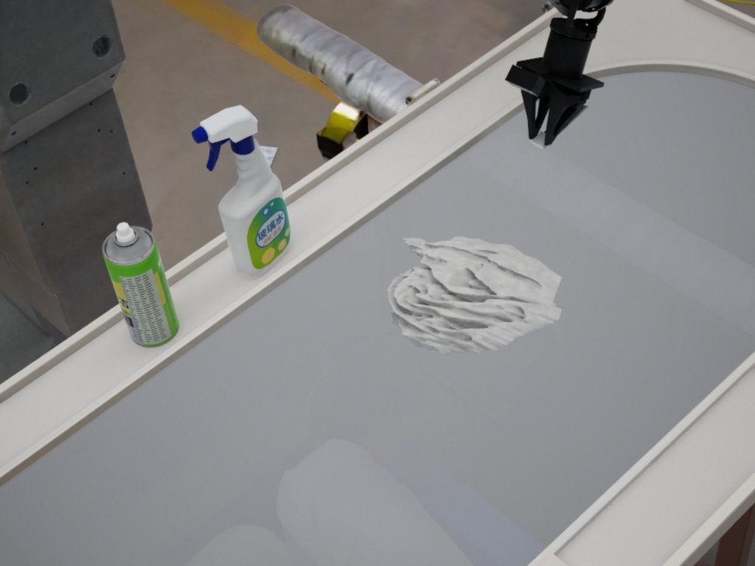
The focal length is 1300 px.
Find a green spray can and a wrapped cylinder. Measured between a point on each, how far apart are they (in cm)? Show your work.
Green spray can: at (135, 281), depth ≈ 156.7 cm
Wrapped cylinder: at (298, 42), depth ≈ 211.2 cm
Offset across the image ≈ 42.3 cm
Depth offset = 211.2 - 156.7 = 54.5 cm
Total distance = √(offset across the image² + depth offset²) = √(42.3² + 54.5²) = 69.0 cm
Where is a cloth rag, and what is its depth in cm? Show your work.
Location: (487, 306)
Opposite edges: (388, 297), (555, 292)
Apparent size = √((555 - 388)² + (297 - 292)²) = 167 px
True size ≈ 21.7 cm
Depth = focal length · true size / apparent size = 1300 · 21.7 / 167 = 168.9 cm
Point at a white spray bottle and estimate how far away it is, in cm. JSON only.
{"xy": [250, 227], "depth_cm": 165.9}
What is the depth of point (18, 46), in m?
1.503
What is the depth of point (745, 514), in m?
1.957
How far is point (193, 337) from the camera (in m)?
1.653
